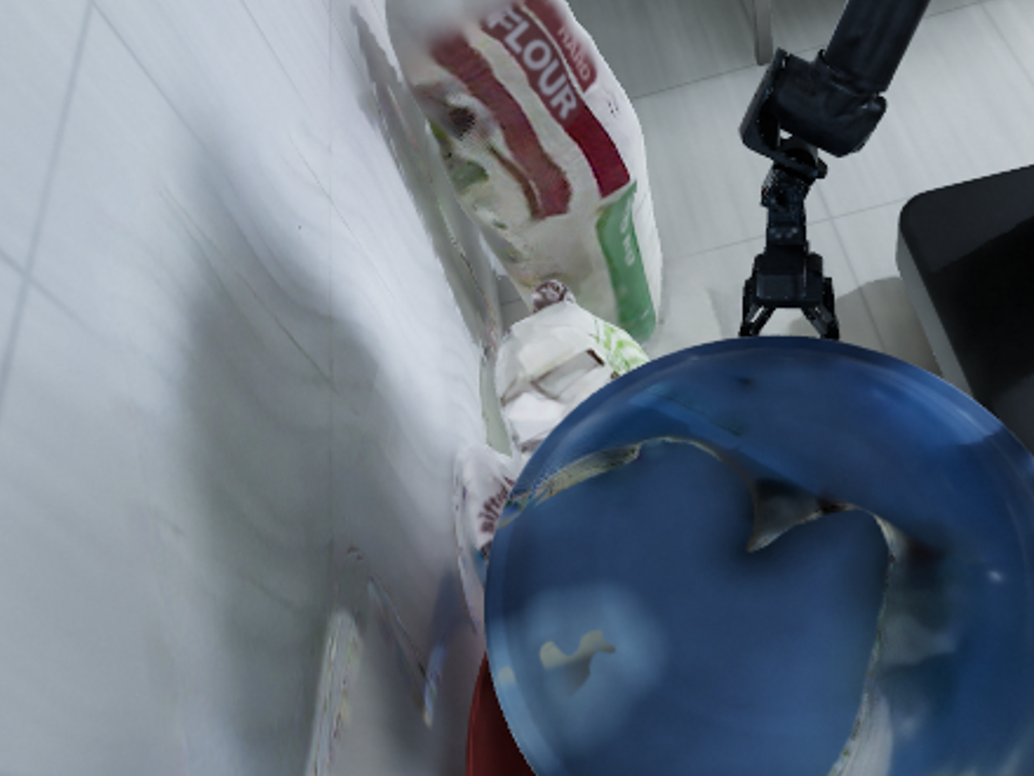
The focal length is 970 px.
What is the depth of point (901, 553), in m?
0.889
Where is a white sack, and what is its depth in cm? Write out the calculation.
Pixel: (572, 175)
Opposite edges: (451, 182), (629, 103)
Size in pixels = √((629 − 451)² + (182 − 103)²) = 195 px
Real size ≈ 31.9 cm
Distance = focal length × real size / size in pixels = 970 × 31.9 / 195 = 158.7 cm
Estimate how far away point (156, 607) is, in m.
0.574
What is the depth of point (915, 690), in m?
0.814
